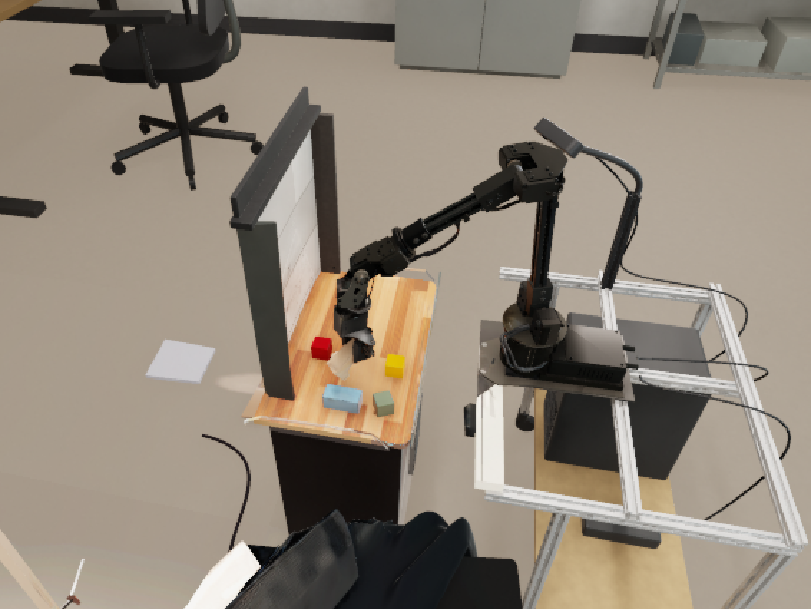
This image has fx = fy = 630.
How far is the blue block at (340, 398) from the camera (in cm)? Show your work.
Real size ≈ 6.5 cm
Edges: (322, 395), (362, 402)
Size in the image = √((362 - 322)² + (402 - 395)²) = 41 px
Distance from the camera = focal length × real size / size in the image = 630 × 6.5 / 41 = 99.9 cm
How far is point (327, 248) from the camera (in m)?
1.265
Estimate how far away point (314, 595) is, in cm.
81.4
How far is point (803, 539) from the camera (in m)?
0.850
